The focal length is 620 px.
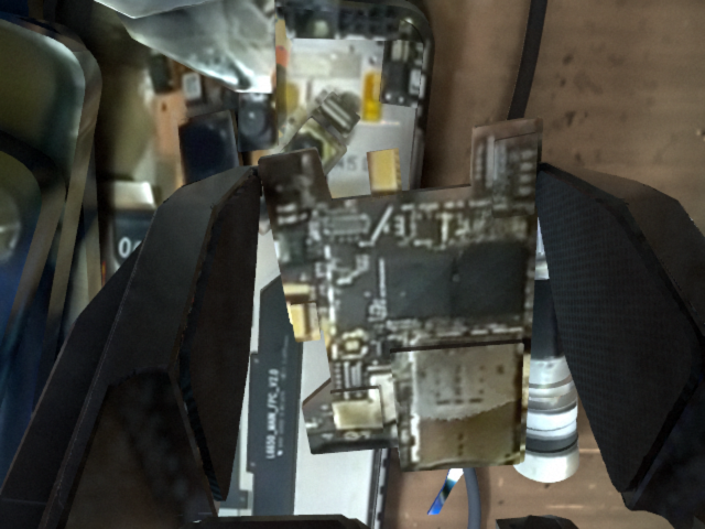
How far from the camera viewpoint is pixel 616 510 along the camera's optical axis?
0.177 metres

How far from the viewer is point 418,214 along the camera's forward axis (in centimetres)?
10.7

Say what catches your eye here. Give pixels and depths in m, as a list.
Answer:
- dark phone motherboard [407, 304]: 0.114 m

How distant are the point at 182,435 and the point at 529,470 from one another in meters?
0.115

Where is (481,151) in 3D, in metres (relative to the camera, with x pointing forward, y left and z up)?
(0.103, -0.021, 0.019)

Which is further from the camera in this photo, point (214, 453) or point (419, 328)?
point (419, 328)

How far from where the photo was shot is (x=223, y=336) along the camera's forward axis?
0.074 metres

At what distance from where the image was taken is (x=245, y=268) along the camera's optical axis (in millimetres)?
90

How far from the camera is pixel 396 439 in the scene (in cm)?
12.5

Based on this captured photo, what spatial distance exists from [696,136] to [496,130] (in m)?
0.070

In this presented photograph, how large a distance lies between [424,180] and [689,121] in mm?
62

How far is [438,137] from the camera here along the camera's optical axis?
0.142 metres

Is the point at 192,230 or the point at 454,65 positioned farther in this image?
the point at 454,65

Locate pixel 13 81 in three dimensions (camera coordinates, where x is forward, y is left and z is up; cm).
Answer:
(10.7, 5.8, 3.1)

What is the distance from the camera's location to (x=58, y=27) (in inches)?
4.63

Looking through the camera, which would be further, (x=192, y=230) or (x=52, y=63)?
(x=52, y=63)

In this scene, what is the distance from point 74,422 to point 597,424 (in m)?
0.063

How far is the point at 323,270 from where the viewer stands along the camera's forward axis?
11.1 centimetres
